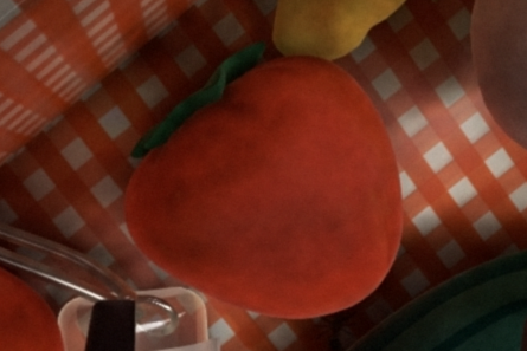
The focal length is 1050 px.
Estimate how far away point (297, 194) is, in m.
0.185
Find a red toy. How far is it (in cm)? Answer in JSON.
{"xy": [258, 167], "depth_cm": 18.5}
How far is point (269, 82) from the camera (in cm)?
19.0
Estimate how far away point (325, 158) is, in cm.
18.5
